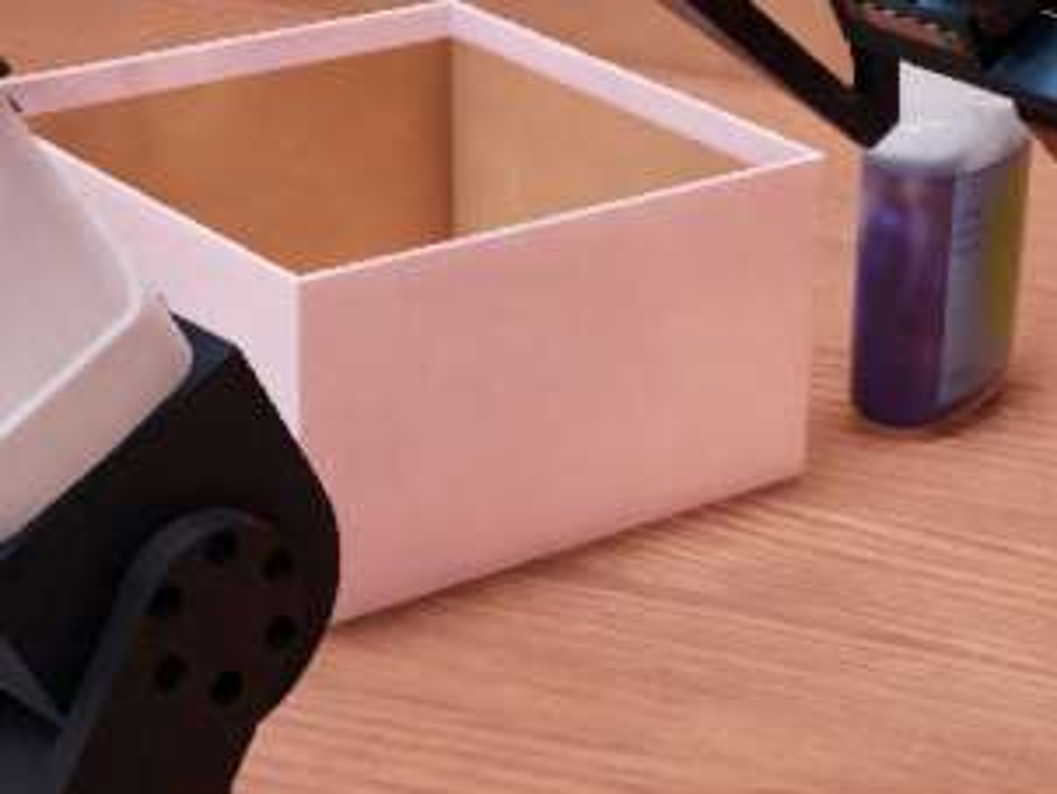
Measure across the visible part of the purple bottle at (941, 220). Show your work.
Actual size: about 10.3 cm
Edge pixels: (929, 426), (949, 105)
Apparent size = sqrt((949 - 929)^2 + (426 - 105)^2) = 322 px
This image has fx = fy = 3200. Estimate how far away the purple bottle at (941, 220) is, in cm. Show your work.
Depth = focal length * actual size / apparent size = 3200 * 10.3 / 322 = 102.4 cm
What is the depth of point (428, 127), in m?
1.060
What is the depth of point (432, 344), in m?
0.858
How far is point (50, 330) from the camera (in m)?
0.525
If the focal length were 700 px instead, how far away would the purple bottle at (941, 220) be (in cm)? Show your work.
Depth = focal length * actual size / apparent size = 700 * 10.3 / 322 = 22.4 cm
